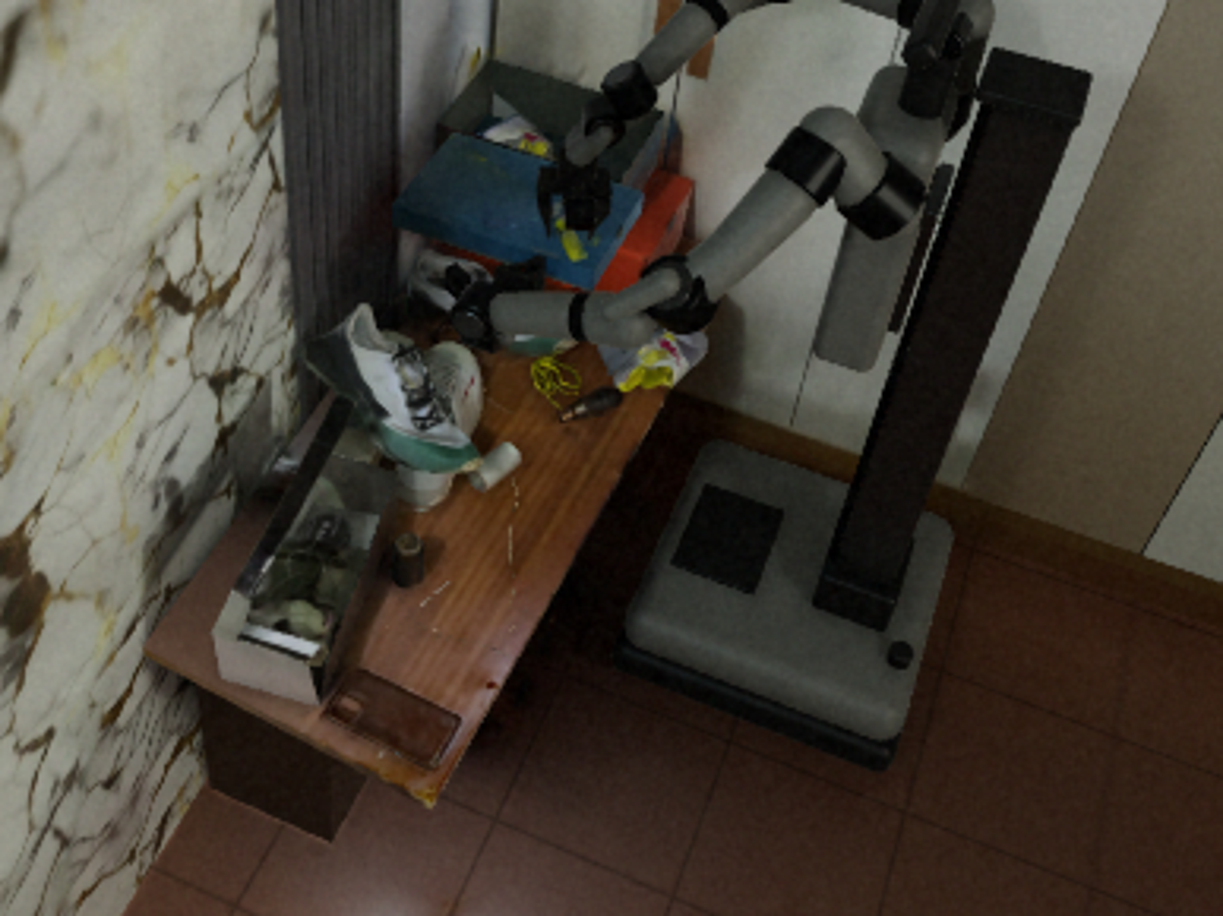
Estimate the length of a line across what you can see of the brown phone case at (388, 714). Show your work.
Actual size ~ 15.9 cm
Edge pixels: (341, 690), (448, 746)
Size in pixels = sqrt((448 - 341)**2 + (746 - 690)**2) = 121 px
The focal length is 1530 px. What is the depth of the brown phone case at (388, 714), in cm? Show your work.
Distance = focal length * actual size / size in pixels = 1530 * 15.9 / 121 = 201.0 cm
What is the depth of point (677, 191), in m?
2.600
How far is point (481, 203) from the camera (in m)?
2.316
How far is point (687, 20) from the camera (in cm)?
209.9
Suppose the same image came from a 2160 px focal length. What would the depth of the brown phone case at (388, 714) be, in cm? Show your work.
Distance = focal length * actual size / size in pixels = 2160 * 15.9 / 121 = 283.8 cm
